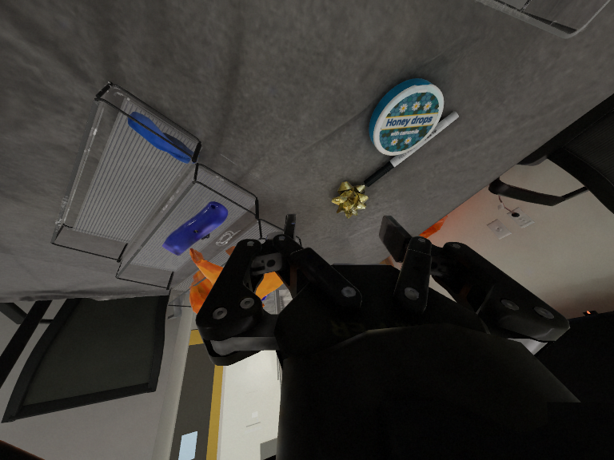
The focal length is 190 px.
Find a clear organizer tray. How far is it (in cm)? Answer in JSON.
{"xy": [134, 172], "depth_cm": 21.9}
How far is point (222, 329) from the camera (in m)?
0.067
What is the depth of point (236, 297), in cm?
7.6
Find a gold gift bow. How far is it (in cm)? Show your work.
Pixel: (353, 200)
Edge pixels: (338, 192), (366, 206)
Apparent size = √((366 - 338)² + (206 - 192)²) = 31 px
Real size ≈ 5.1 cm
Depth = focal length · real size / apparent size = 190 · 5.1 / 31 = 31.3 cm
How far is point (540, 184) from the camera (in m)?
1.093
